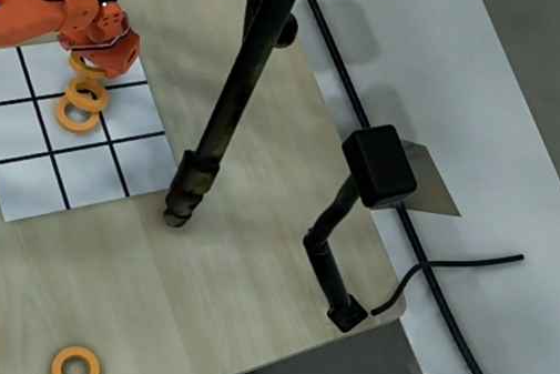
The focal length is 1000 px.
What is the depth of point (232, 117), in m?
0.90
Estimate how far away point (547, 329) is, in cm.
120.6
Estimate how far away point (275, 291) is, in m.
1.04
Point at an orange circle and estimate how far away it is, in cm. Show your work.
Pixel: (94, 366)
Edges: (51, 370), (99, 370)
Size in pixels = 99 - 51 = 48 px
True size ~ 4.3 cm
Distance = focal length * true size / size in pixels = 1000 * 4.3 / 48 = 89.6 cm
